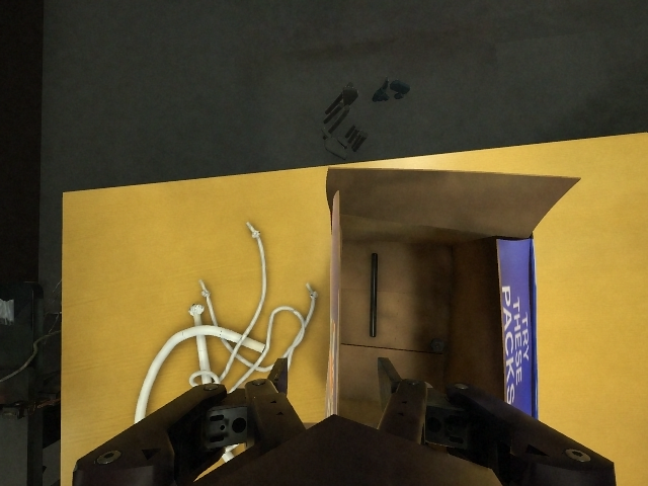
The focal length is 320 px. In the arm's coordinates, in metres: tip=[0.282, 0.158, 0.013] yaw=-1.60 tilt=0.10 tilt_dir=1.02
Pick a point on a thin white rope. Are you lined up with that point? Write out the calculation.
Thin white rope: at (253, 366)
Where the gripper would land: (334, 365)
Offset right in the picture ≈ -0.134 m
Offset up in the picture ≈ -0.077 m
Picture right, in the arm's axes = (cos(yaw), sin(yaw)) = (cos(-1.60), sin(-1.60)) = (-0.029, -1.000)
Picture up, in the arm's axes = (-sin(yaw), cos(yaw)) = (1.000, -0.029)
Move = offset right × picture right + offset up × picture up = -0.134 × (-0.029, -1.000) + (-0.077) × (1.000, -0.029) = (-0.073, 0.136) m
Target = tip + move = (0.282, 0.158) + (-0.073, 0.136) = (0.209, 0.294) m
Length of the move = √((-0.073)² + 0.136²) = 0.154 m
Lined up (within 0.02 m)? 0.154 ≥ 0.02, so no
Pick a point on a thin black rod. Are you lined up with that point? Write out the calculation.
Thin black rod: at (374, 284)
Where the gripper would land: (334, 365)
Offset right in the picture ≈ 0.045 m
Offset up in the picture ≈ 0.043 m
Picture right, in the arm's axes = (cos(yaw), sin(yaw)) = (cos(-1.60), sin(-1.60)) = (-0.029, -1.000)
Picture up, in the arm's axes = (-sin(yaw), cos(yaw)) = (1.000, -0.029)
Move = offset right × picture right + offset up × picture up = 0.045 × (-0.029, -1.000) + 0.043 × (1.000, -0.029) = (0.042, -0.046) m
Target = tip + move = (0.282, 0.158) + (0.042, -0.046) = (0.324, 0.112) m
Length of the move = √(0.042² + (-0.046)²) = 0.062 m
Lined up (within 0.02 m)? 0.062 ≥ 0.02, so no
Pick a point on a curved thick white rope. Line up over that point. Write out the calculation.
Curved thick white rope: at (200, 329)
Where the gripper would land: (334, 365)
Offset right in the picture ≈ -0.209 m
Offset up in the picture ≈ -0.022 m, ignoring height (the point only appears above the landing spot because of the viewpoint)
Picture right, in the arm's axes = (cos(yaw), sin(yaw)) = (cos(-1.60), sin(-1.60)) = (-0.029, -1.000)
Picture up, in the arm's axes = (-sin(yaw), cos(yaw)) = (1.000, -0.029)
Move = offset right × picture right + offset up × picture up = -0.209 × (-0.029, -1.000) + (-0.022) × (1.000, -0.029) = (-0.016, 0.210) m
Target = tip + move = (0.282, 0.158) + (-0.016, 0.210) = (0.266, 0.368) m
Length of the move = √((-0.016)² + 0.210²) = 0.211 m
Lined up before the move (within 0.02 m)? 0.211 ≥ 0.02, so no
